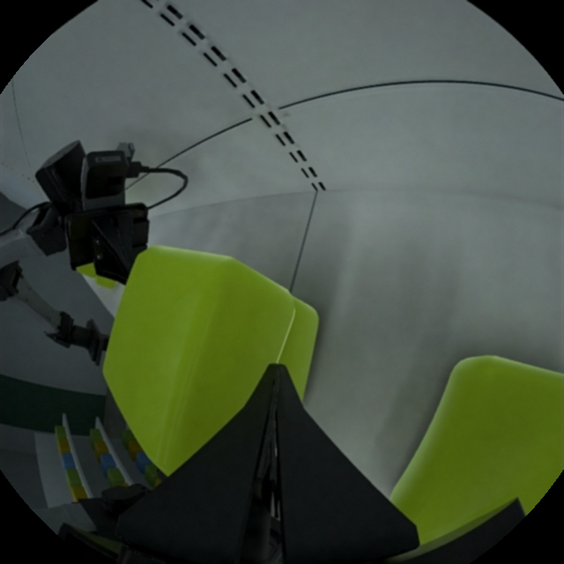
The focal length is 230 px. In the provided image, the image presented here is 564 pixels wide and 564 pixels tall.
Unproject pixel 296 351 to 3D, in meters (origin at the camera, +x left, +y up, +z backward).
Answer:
(-0.010, -0.049, -0.162)

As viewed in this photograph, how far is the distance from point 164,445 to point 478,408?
150mm

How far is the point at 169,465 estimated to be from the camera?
0.08 metres

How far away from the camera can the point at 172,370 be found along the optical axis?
0.291ft

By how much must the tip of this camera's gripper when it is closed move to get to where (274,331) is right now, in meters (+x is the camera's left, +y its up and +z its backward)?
(0.001, 0.014, -0.026)

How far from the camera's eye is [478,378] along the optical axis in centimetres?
7.9

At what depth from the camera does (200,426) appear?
88 millimetres

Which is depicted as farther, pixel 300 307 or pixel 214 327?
pixel 300 307

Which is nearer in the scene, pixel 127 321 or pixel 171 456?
pixel 171 456

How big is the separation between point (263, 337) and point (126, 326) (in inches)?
3.73

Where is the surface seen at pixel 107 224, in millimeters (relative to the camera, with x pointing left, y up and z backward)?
(170, 56, -179)

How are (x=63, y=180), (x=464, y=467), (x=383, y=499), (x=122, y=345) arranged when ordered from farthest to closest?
(x=63, y=180) → (x=122, y=345) → (x=464, y=467) → (x=383, y=499)

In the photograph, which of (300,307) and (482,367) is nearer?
(482,367)

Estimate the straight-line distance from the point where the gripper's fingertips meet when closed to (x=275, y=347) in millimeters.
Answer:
30

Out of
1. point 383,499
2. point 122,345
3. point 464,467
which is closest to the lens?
point 383,499

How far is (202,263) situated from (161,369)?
5.5 centimetres

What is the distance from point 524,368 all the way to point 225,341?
15.1 centimetres

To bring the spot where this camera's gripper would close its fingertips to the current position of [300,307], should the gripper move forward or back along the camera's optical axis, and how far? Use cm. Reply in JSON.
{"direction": "forward", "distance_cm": 7.2}

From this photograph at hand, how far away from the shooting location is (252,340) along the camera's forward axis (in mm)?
107

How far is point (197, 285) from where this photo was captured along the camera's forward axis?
96 millimetres

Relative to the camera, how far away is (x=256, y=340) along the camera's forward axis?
0.11 metres

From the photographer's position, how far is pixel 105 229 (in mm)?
175

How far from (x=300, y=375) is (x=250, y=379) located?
0.07 metres

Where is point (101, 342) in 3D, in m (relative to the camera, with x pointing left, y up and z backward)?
(0.488, -0.164, -0.486)

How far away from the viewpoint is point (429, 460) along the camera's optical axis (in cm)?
7.8

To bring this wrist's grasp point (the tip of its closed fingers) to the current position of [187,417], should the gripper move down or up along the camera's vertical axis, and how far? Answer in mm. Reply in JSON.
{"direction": "down", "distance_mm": 20}
